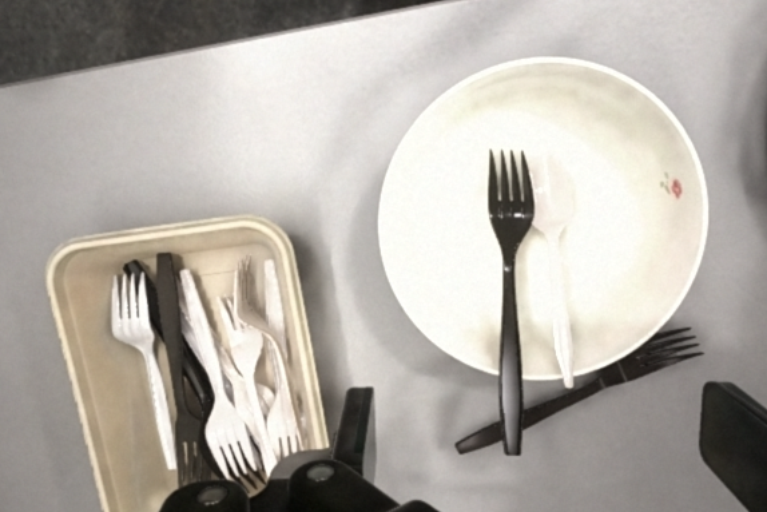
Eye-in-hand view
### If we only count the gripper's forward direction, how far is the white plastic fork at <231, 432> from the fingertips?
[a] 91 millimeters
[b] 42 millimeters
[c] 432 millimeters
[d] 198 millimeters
d

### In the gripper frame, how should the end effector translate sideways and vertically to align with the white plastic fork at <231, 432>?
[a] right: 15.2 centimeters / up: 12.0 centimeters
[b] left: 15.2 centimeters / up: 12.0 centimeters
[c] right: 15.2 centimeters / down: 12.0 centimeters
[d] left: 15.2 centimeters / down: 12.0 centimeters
d

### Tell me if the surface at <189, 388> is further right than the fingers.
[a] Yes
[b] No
b

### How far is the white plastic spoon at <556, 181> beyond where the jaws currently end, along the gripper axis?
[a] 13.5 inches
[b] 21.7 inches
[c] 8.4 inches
c

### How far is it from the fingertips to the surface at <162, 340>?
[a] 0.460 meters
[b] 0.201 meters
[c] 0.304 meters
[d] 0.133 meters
c

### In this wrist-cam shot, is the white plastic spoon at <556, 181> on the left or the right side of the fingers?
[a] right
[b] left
a

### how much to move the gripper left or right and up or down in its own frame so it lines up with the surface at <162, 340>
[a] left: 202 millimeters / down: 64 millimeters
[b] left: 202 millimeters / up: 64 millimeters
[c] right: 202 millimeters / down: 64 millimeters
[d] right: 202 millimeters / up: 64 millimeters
a

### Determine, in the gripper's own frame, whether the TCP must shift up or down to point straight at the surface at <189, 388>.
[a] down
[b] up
a

